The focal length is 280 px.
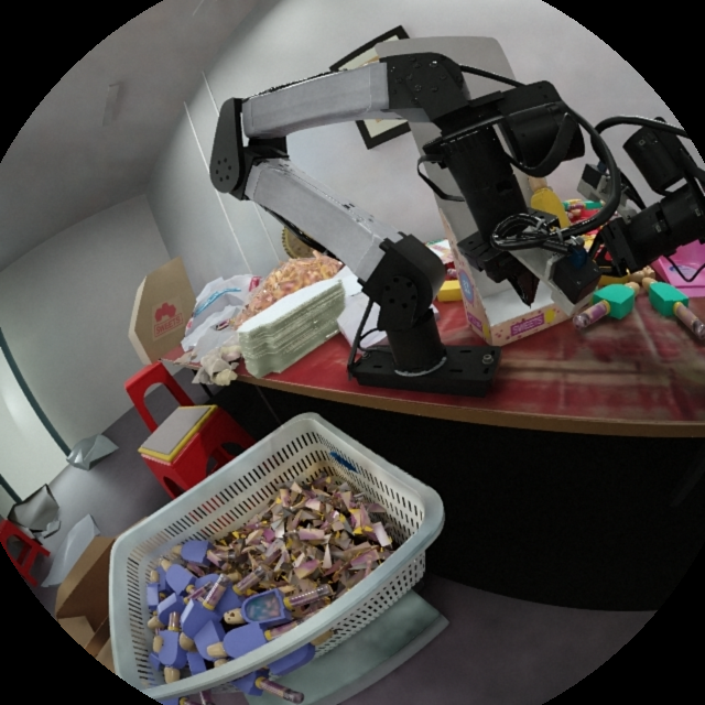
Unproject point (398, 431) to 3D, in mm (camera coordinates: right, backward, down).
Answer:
(198, -1153, 342)

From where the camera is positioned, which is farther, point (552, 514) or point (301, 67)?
point (301, 67)

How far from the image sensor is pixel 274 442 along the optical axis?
548mm

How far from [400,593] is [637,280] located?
719mm

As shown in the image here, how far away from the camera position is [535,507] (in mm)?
606

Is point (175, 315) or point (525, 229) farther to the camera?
point (175, 315)

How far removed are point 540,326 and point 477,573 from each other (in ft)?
2.17

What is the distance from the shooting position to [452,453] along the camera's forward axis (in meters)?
0.94

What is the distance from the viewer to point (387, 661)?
0.27 metres

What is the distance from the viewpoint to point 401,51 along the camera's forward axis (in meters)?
0.21

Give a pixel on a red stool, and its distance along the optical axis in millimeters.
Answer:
(180,469), 662 millimeters

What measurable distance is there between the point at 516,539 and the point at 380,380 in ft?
2.21

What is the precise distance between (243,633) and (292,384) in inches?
17.13

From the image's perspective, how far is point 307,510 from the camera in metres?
0.49

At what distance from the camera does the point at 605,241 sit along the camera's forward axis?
20.8 centimetres

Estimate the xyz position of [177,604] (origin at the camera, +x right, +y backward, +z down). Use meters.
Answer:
(-0.315, -0.274, 0.455)

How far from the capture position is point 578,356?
0.26 metres

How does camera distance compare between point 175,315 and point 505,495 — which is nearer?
point 505,495
